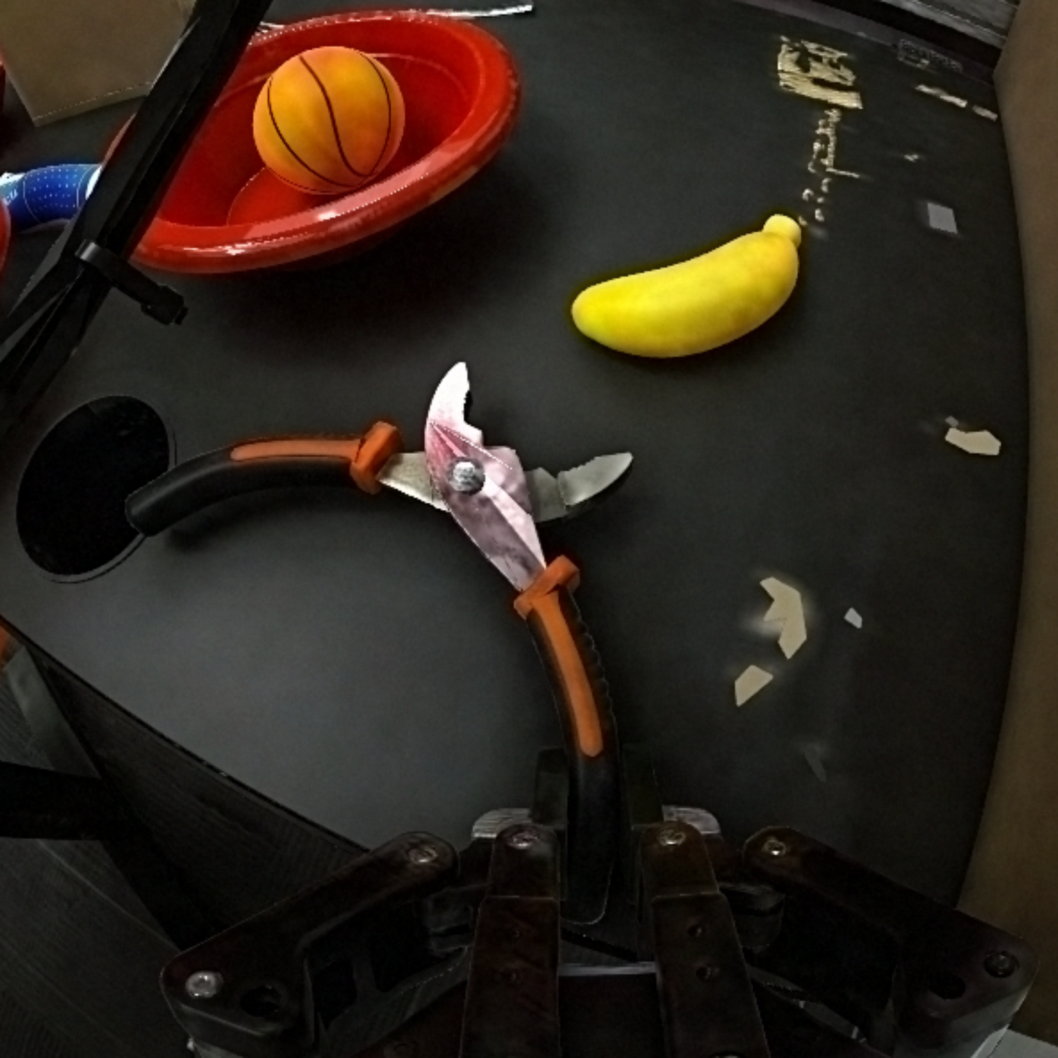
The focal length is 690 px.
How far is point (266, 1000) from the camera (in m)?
0.070
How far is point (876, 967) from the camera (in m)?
0.091
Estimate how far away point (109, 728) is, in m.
0.831
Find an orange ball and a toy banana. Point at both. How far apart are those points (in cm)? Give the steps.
Orange ball: at (316, 141), depth ≈ 22.2 cm
Toy banana: at (687, 297), depth ≈ 20.4 cm
Difference across the image ≈ 14.6 cm
Depth difference = 22.2 − 20.4 = 1.8 cm
Straight-line distance = √(difference across the image² + depth difference²) = √(14.6² + 1.8²) = 14.7 cm
